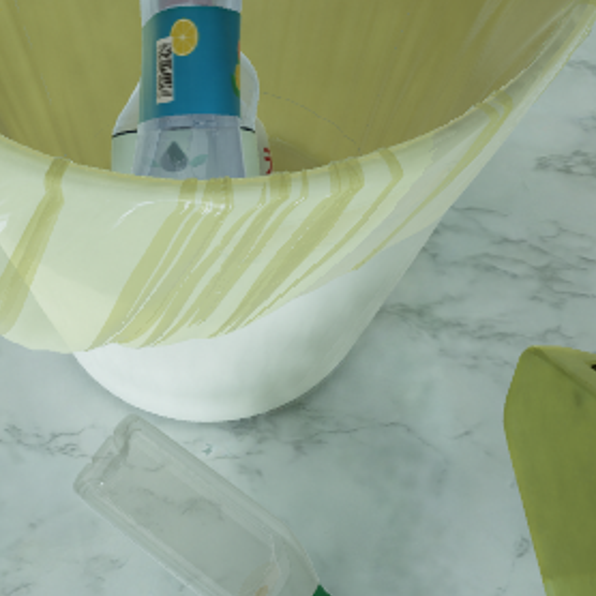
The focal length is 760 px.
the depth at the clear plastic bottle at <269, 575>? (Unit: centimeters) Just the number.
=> 39.5
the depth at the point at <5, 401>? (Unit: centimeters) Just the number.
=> 46.8
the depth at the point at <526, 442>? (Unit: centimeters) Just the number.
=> 10.0
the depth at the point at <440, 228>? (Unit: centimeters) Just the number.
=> 55.8
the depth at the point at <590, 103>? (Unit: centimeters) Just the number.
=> 61.9
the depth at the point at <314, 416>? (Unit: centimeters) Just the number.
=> 48.9
